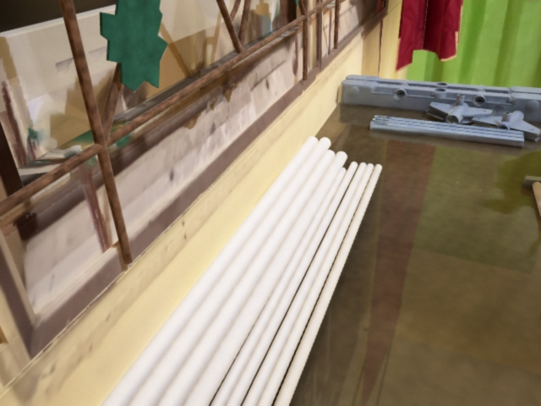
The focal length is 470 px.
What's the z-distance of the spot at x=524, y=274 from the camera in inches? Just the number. 21.6
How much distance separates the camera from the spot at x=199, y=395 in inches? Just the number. 15.7
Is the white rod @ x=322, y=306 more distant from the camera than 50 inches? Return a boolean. false
